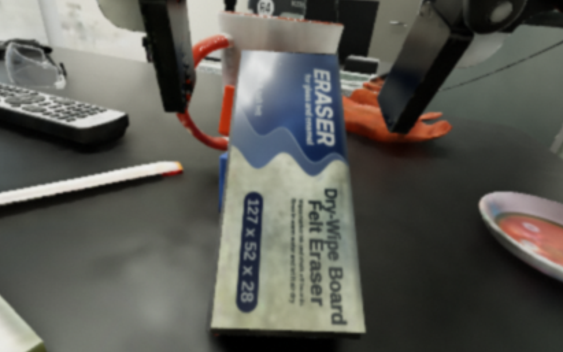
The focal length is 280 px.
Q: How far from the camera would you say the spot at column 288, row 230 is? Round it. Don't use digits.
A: Eleven centimetres
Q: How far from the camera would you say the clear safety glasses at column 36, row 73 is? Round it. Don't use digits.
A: Thirty-five centimetres
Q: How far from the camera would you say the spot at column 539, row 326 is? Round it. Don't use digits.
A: Fourteen centimetres
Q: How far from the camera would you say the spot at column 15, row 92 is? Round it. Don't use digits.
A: Twenty-seven centimetres
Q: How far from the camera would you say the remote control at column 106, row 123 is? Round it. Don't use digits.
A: Twenty-three centimetres
